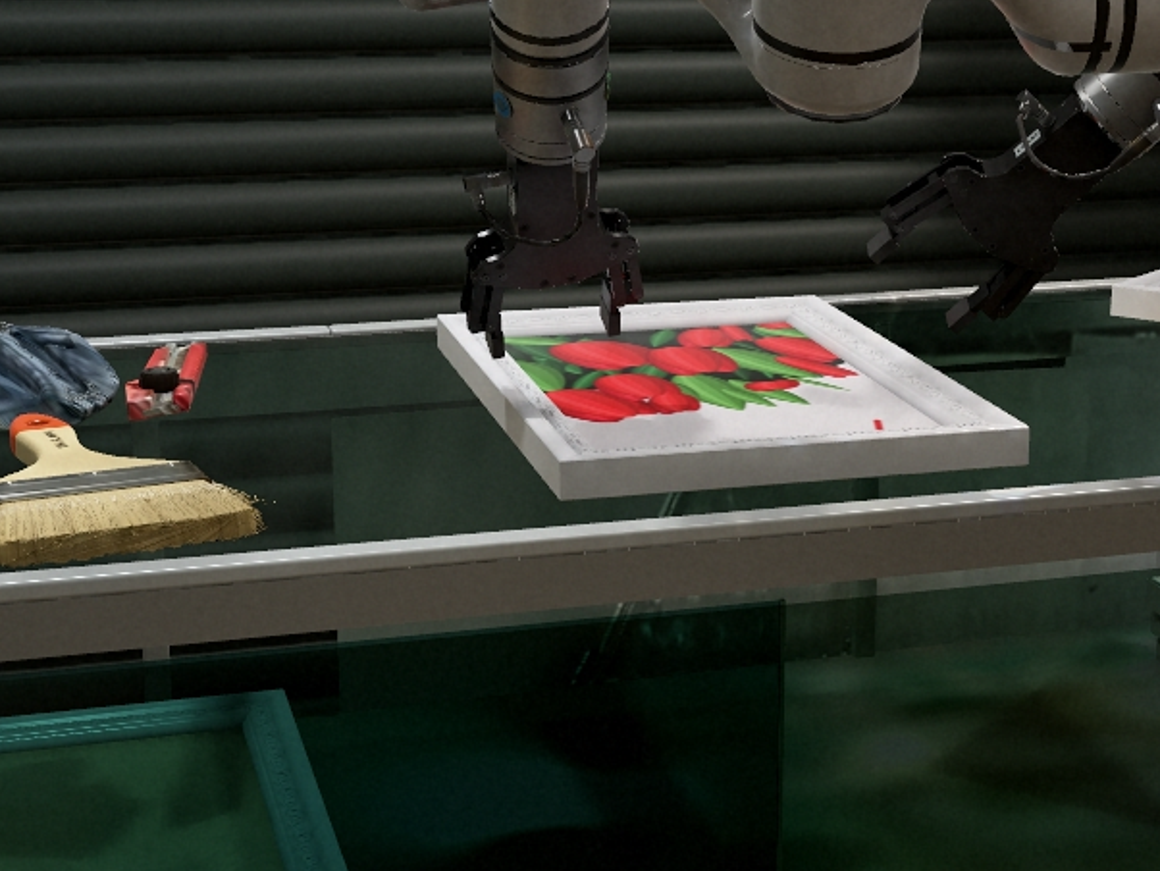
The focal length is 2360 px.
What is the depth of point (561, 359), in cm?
142.8
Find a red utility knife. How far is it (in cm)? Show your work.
Pixel: (151, 395)
Opposite edges: (125, 385), (200, 376)
Span in pixels = √((200 - 125)² + (385 - 376)²) = 76 px
Real span ≈ 4.5 cm
Distance from the camera = focal length × real span / span in pixels = 2360 × 4.5 / 76 = 139.7 cm
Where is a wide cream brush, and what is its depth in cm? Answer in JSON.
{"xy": [79, 505], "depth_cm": 108.8}
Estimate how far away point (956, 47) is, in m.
3.275
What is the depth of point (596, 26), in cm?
113.0
